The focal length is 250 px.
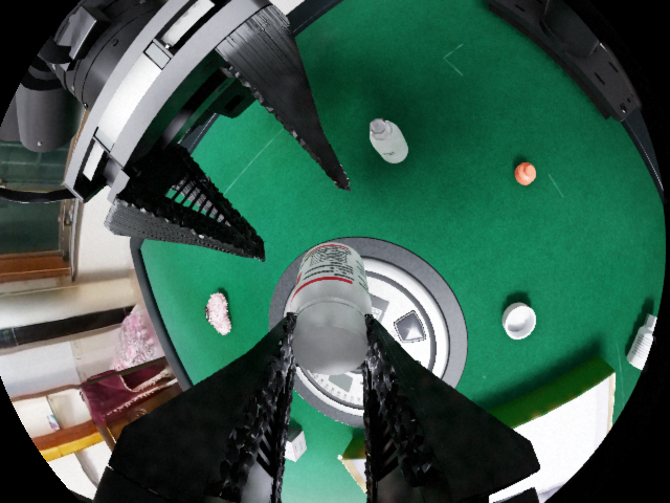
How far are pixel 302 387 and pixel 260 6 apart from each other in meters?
0.342

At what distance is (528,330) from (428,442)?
0.686 ft

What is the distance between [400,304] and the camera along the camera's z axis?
0.226m

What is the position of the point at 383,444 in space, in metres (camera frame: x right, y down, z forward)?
(0.016, 0.065, 0.064)

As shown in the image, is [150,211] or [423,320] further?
[423,320]

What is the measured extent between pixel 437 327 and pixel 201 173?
0.223 m

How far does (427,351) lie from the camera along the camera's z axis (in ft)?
0.707

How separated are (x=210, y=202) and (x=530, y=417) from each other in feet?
0.987

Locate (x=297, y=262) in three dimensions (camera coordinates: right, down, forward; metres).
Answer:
(-0.042, 0.012, 0.273)

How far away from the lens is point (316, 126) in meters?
0.076

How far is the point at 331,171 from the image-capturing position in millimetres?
96

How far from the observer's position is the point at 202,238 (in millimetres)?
94

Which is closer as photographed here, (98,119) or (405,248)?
(98,119)

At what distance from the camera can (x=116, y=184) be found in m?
0.072

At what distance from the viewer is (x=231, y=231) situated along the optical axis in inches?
4.49

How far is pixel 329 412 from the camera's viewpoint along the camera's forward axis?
26.8 cm

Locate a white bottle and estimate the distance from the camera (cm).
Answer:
(389, 143), 17.7 cm

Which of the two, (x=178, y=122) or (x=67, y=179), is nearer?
(x=67, y=179)
